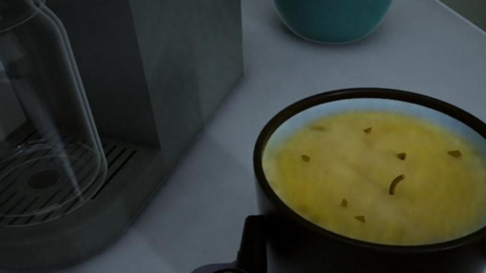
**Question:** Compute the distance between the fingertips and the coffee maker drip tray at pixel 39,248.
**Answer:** 19.8 cm

